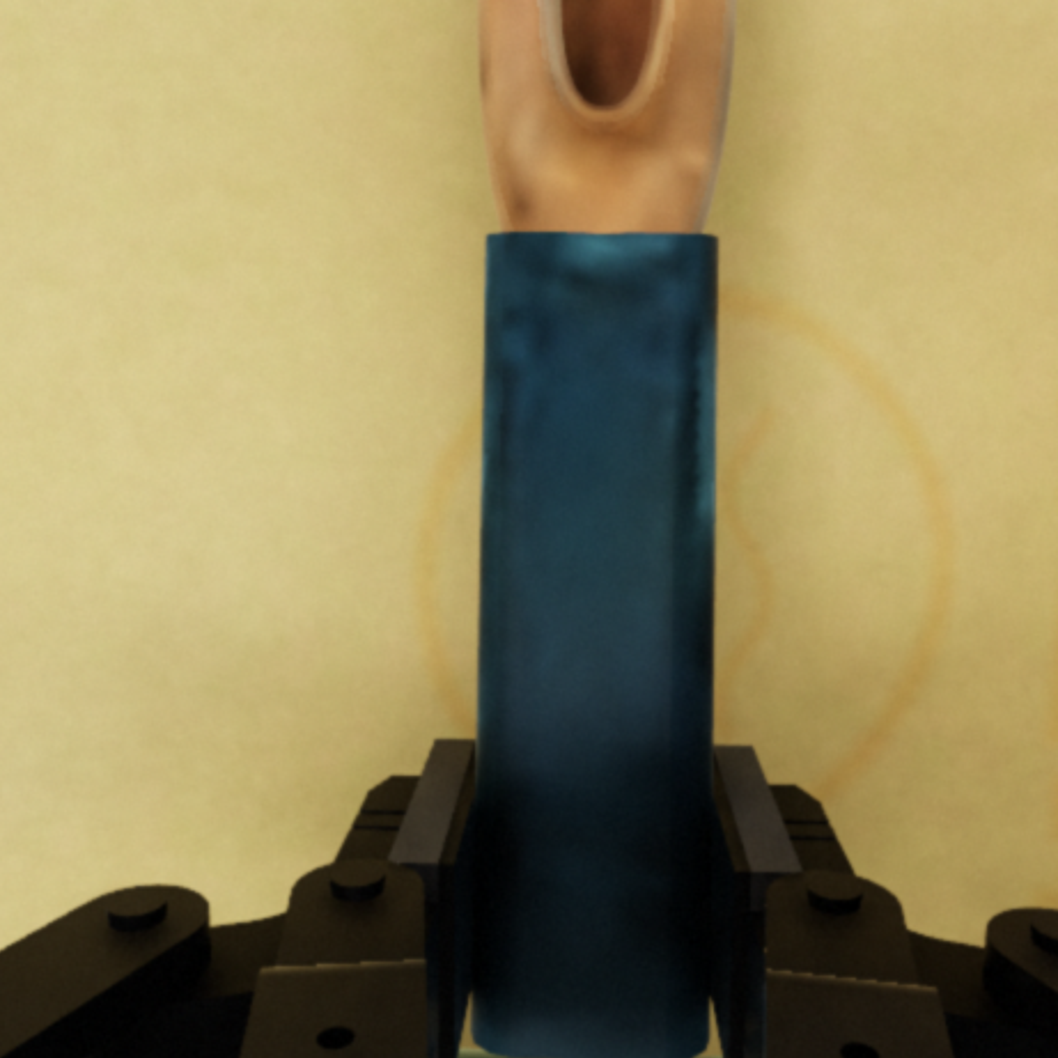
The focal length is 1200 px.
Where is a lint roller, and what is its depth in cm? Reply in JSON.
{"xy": [636, 366], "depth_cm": 13.2}
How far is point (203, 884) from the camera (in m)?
0.166
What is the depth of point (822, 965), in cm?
9.8
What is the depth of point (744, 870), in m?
0.116
